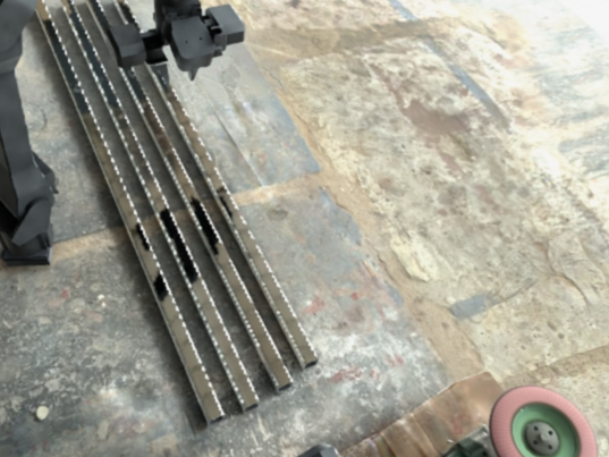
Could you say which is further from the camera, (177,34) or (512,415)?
(177,34)

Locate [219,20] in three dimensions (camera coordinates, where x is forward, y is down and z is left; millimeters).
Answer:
(789, -288, 119)

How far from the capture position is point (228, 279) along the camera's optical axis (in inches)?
32.88

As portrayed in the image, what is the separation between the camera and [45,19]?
110.7 cm

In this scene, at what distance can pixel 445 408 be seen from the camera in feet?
2.28

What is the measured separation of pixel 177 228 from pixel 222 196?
0.10m

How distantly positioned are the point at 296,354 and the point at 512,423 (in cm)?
30.6

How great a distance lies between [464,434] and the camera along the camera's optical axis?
2.231 ft

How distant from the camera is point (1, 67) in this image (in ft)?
1.88

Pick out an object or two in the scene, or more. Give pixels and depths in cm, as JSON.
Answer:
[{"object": "metal bar", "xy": [155, 284], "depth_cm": 81.2}, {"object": "green angle grinder", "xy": [551, 439], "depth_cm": 58.6}]

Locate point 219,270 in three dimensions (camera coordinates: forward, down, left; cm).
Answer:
(85.2, 6.3, 12.8)

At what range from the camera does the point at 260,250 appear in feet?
2.87

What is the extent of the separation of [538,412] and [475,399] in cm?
11.2

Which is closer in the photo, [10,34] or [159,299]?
[10,34]

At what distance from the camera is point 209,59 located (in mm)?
742

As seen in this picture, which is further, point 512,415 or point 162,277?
point 162,277

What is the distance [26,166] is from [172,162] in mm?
282

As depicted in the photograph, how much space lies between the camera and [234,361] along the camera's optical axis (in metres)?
0.77
